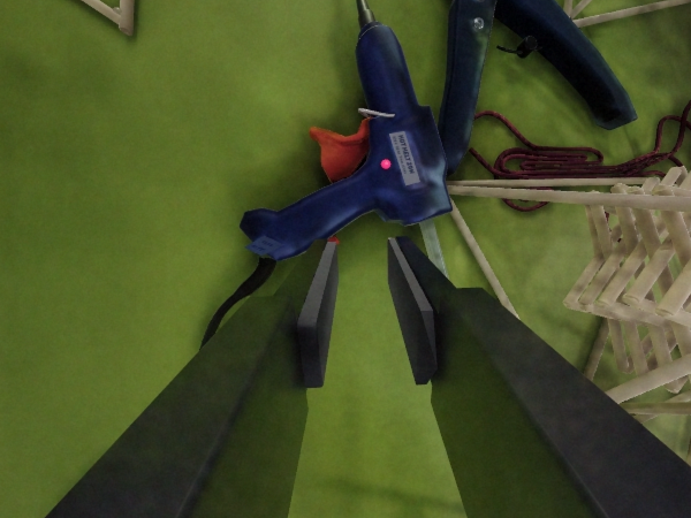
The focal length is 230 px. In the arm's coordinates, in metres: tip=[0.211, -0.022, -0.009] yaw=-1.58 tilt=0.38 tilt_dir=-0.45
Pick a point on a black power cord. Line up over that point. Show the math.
Black power cord: pixel (263, 271)
Spot straight below the gripper: (343, 255)
Offset right in the picture ≈ -0.041 m
Offset up in the picture ≈ -0.005 m
Picture right, in the arm's axes = (cos(yaw), sin(yaw)) = (cos(-1.58), sin(-1.58)) = (-0.009, -1.000)
Picture up, in the arm's axes = (-sin(yaw), cos(yaw)) = (1.000, -0.009)
Move = offset right × picture right + offset up × picture up = -0.041 × (-0.009, -1.000) + (-0.005) × (1.000, -0.009) = (-0.005, 0.041) m
Target = tip + move = (0.211, -0.022) + (-0.005, 0.041) = (0.206, 0.019) m
Length of the move = √((-0.005)² + 0.041²) = 0.041 m
Lined up before moving (within 0.02 m)? 0.041 ≥ 0.02, so no
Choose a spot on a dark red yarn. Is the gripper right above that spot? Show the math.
Dark red yarn: pixel (477, 154)
Spot straight below the gripper: (343, 255)
Offset right in the picture ≈ 0.090 m
Offset up in the picture ≈ 0.063 m
Picture right, in the arm's axes = (cos(yaw), sin(yaw)) = (cos(-1.58), sin(-1.58)) = (-0.009, -1.000)
Picture up, in the arm's axes = (-sin(yaw), cos(yaw)) = (1.000, -0.009)
Move = offset right × picture right + offset up × picture up = 0.090 × (-0.009, -1.000) + 0.063 × (1.000, -0.009) = (0.062, -0.091) m
Target = tip + move = (0.211, -0.022) + (0.062, -0.091) = (0.273, -0.113) m
Length of the move = √(0.062² + (-0.091)²) = 0.110 m
Lined up (within 0.02 m)? 0.110 ≥ 0.02, so no
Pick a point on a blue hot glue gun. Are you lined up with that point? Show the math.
Blue hot glue gun: pixel (399, 135)
Spot straight below the gripper: (343, 255)
Offset right in the picture ≈ 0.028 m
Offset up in the picture ≈ 0.061 m
Picture right, in the arm's axes = (cos(yaw), sin(yaw)) = (cos(-1.58), sin(-1.58)) = (-0.009, -1.000)
Picture up, in the arm's axes = (-sin(yaw), cos(yaw)) = (1.000, -0.009)
Move = offset right × picture right + offset up × picture up = 0.028 × (-0.009, -1.000) + 0.061 × (1.000, -0.009) = (0.061, -0.029) m
Target = tip + move = (0.211, -0.022) + (0.061, -0.029) = (0.272, -0.051) m
Length of the move = √(0.061² + (-0.029)²) = 0.068 m
Lined up (within 0.02 m)? 0.068 ≥ 0.02, so no
